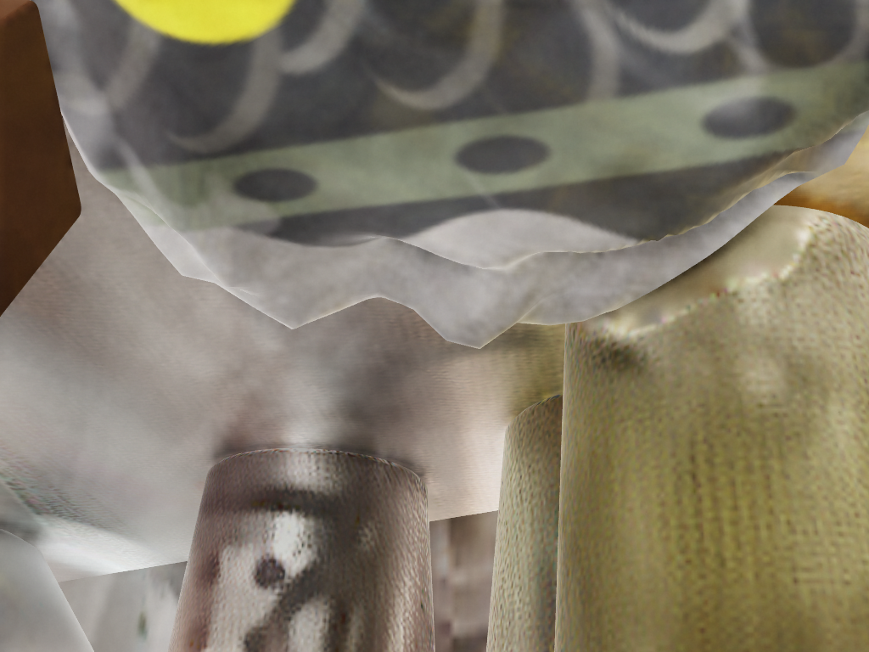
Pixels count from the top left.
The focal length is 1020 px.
Please estimate how far pixel (x=122, y=360) lies ahead of the gripper tips along its pointing axis. Answer in mm. Tell me briefly.

Measured along the approach axis, the fingertips are short of pixel (x=122, y=360) by 95 millimetres.

how far from pixel (x=284, y=257) are the gripper tips right now
Answer in mm. Tell me briefly.

Distance from the claw tips to pixel (x=284, y=257) is estimated at 40 millimetres.

How far to go forward till I'm level with pixel (x=297, y=424), in mm? Tell me briefly.

The approach-axis offset between the TCP and pixel (x=297, y=424) is 120 millimetres.

Does pixel (x=297, y=424) lie on the left-hand or right-hand side of the gripper? Tell me briefly.

The lateral correction needed for pixel (x=297, y=424) is to the left.

So is pixel (x=122, y=360) left of the fingers, or right of them? Tell me briefly.

In this image, pixel (x=122, y=360) sits on the gripper's left.

